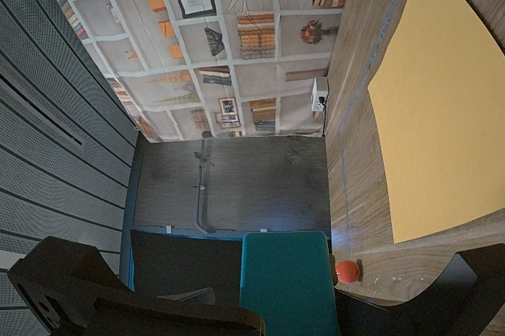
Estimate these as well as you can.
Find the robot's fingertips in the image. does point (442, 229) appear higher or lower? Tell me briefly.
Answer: Point (442, 229) is higher in the image.
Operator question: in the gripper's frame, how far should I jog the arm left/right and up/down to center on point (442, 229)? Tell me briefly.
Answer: Shift 0.190 m to the right and 0.036 m down.
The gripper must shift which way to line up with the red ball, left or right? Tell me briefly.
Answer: Pretty sure it's right.
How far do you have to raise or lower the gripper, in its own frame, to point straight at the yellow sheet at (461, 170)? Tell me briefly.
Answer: Should be 0.039 m up.
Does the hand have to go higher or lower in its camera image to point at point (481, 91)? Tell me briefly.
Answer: Shift up.
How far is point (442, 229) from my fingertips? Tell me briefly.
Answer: About 0.218 m straight-line.
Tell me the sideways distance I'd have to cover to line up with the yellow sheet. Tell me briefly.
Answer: That's 0.190 m to the right.
